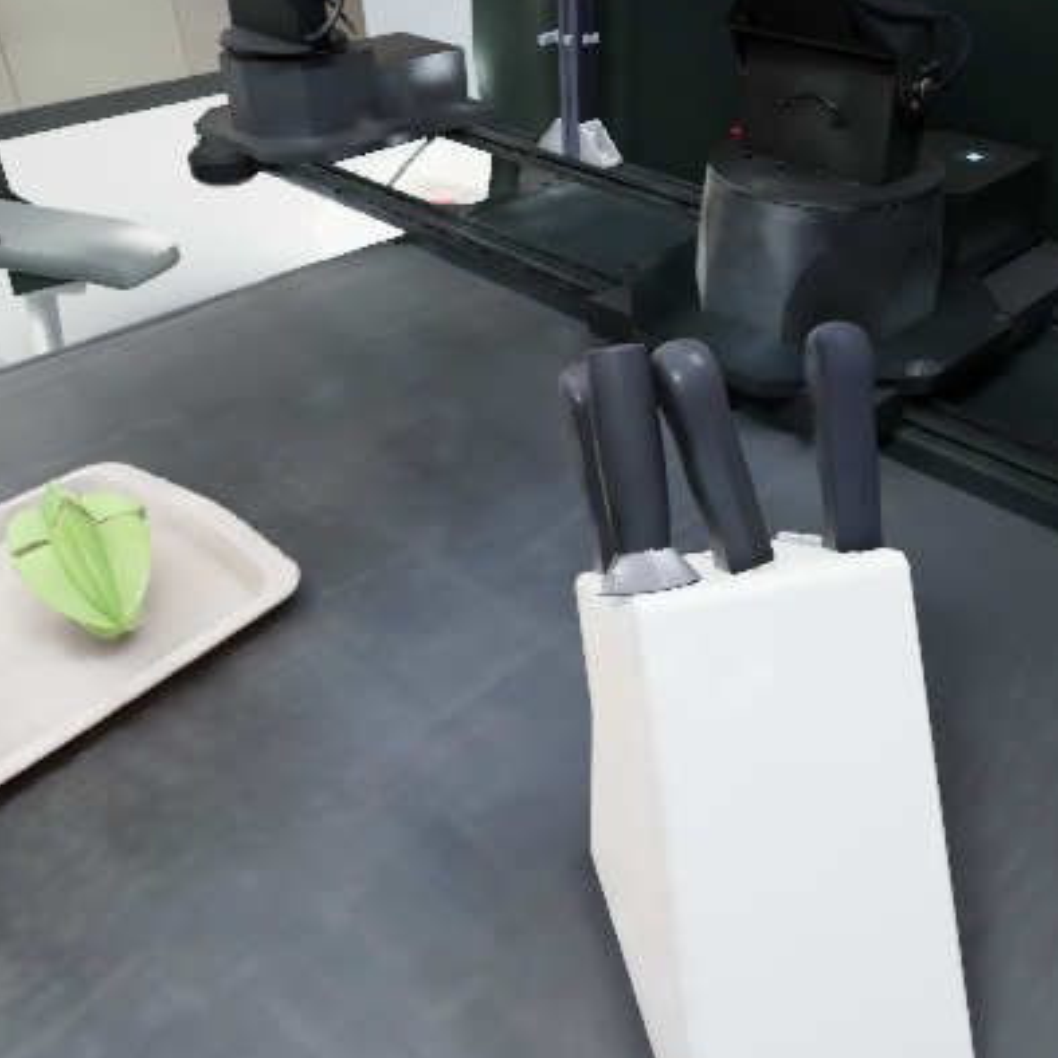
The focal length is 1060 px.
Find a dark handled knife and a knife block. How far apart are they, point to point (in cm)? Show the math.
Dark handled knife: pixel (825, 369), depth ≈ 25.1 cm
Knife block: pixel (780, 715), depth ≈ 24.1 cm
Gap across the image ≈ 8.1 cm
Depth gap = 25.1 - 24.1 = 1.0 cm
Straight-line distance = √(gap across the image² + depth gap²) = √(8.1² + 1.0²) = 8.2 cm
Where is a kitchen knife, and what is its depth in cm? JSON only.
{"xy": [742, 535], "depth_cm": 24.6}
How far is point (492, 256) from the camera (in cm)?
71.8
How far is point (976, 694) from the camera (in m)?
0.40
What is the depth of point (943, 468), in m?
0.53
